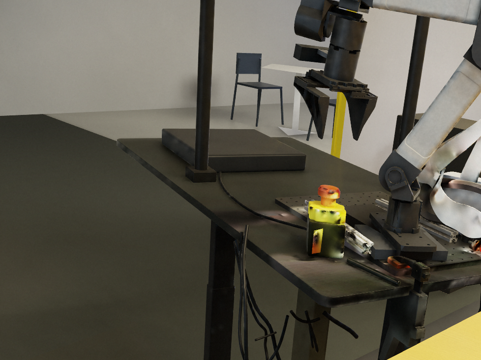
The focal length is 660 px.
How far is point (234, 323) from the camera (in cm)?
308.2
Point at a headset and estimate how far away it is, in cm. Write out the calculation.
Location: (475, 213)
Endpoints: (448, 139), (477, 238)
Span in the image = √((477 - 448)² + (238 - 139)²) = 103 px
True span ≈ 20.3 cm
Distance from the camera = focal length · true span / span in the image = 660 · 20.3 / 103 = 130.1 cm
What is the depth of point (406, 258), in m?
1.139
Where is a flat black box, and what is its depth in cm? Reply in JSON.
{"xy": [265, 154], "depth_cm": 174.5}
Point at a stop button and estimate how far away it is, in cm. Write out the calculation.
Location: (328, 211)
Endpoints: (324, 257), (328, 185)
Span in the image = √((328 - 324)² + (257 - 185)²) = 72 px
True span ≈ 13.0 cm
Distance from the camera = focal length · true span / span in the image = 660 · 13.0 / 72 = 119.2 cm
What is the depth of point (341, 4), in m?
1.115
